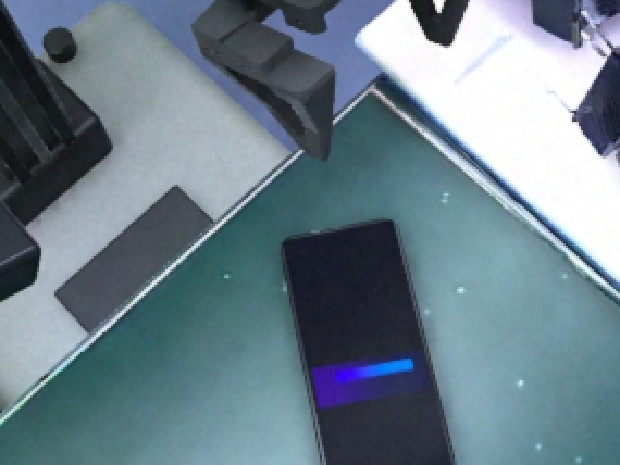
Please tell me the depth of the black smartphone near column 370, row 281 as seen from the camera. Answer in centimeters. 54.8
I'd like to know the distance between the black smartphone near column 370, row 281 and point column 131, row 98. Answer in centimeters. 75.0
closer to camera: point column 442, row 151 or point column 131, row 98? point column 442, row 151
What distance is point column 116, row 53 from the camera at? Answer in centimeters. 124.7
